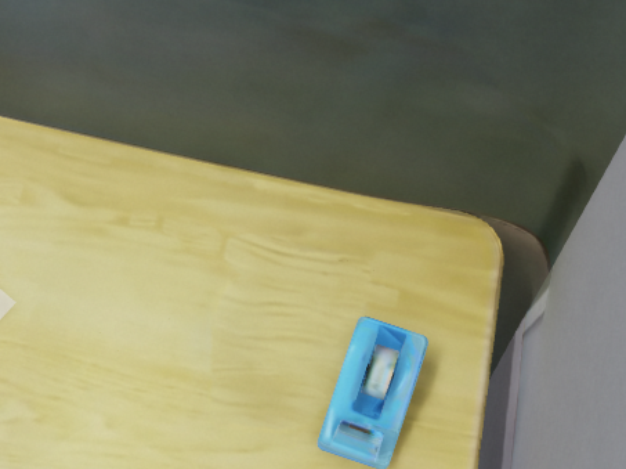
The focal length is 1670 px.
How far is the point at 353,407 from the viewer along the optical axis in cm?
119.3

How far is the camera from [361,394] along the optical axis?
1.217m

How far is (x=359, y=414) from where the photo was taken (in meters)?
1.192

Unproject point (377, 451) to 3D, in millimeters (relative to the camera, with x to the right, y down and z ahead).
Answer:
(46, 153, 1180)

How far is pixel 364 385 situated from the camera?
1183 mm

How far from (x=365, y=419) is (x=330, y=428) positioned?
0.025 meters

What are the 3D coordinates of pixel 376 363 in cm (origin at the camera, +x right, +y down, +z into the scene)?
(4.5, 9.1, 118.0)

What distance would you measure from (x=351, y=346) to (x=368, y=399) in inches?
1.84

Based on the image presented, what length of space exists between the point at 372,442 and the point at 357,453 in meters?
0.025

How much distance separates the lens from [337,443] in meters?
1.184

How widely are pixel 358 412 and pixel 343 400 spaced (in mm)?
14

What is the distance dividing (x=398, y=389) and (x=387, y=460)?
5.1 centimetres

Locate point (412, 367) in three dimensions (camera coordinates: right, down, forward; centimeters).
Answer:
(7.1, 9.5, 119.2)

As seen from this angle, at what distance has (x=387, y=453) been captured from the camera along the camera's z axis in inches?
46.85

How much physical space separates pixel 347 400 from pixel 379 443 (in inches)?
1.77

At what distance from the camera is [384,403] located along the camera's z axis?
3.917 ft

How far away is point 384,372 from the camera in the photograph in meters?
1.179

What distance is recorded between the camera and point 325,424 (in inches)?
47.00
